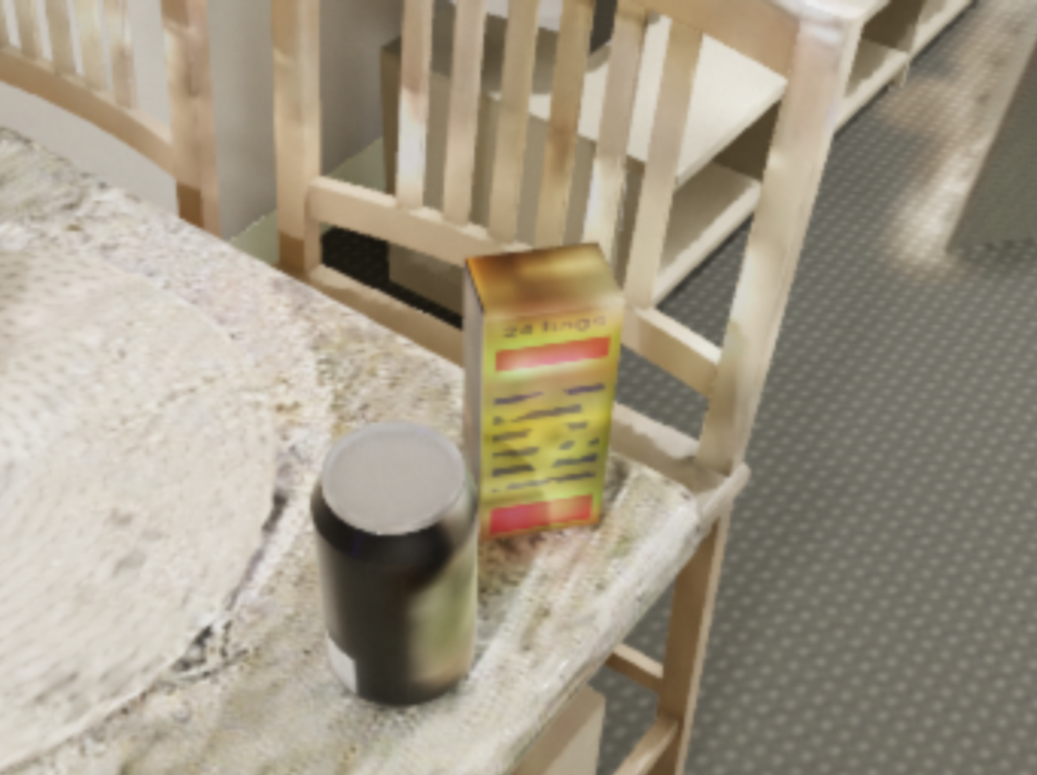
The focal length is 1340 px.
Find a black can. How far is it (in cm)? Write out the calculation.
Location: (399, 524)
Edges: (317, 563), (476, 563)
Size in the image = 476 - 317 = 159 px
Real size ≈ 6.3 cm
Depth = focal length × real size / size in the image = 1340 × 6.3 / 159 = 53.1 cm
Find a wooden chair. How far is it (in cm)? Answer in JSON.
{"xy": [801, 150], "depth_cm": 88.8}
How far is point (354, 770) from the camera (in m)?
0.562
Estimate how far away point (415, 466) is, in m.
0.520
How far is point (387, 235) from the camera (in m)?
1.184
